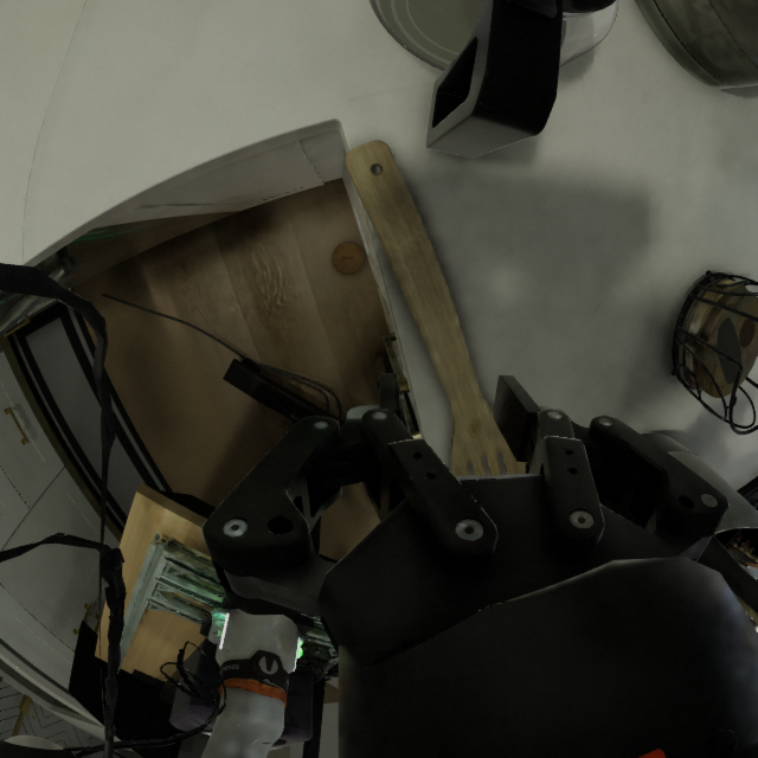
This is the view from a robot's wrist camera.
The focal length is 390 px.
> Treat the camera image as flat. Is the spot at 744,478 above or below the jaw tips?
The spot at 744,478 appears below the jaw tips in the camera image.
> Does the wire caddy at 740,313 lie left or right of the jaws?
Right, I think.
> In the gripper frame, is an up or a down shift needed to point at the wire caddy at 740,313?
In gripper coordinates, pointing straight at the wire caddy at 740,313 requires the gripper to move up.
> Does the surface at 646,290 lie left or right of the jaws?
Right, I think.
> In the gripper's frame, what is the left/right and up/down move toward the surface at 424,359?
In gripper coordinates, pointing the fingers straight at the surface at 424,359 calls for a shift of 1 millimetre to the right and 15 millimetres down.
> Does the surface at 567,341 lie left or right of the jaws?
Right, I think.
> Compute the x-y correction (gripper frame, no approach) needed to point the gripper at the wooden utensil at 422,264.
Shift 4 millimetres to the left and 48 millimetres up.
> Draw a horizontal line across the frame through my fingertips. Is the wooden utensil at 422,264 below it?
Nope.
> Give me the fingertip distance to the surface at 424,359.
Estimated at 85 millimetres.
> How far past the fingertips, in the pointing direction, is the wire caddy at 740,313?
35 millimetres in the pointing direction.
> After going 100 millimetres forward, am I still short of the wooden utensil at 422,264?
Nope
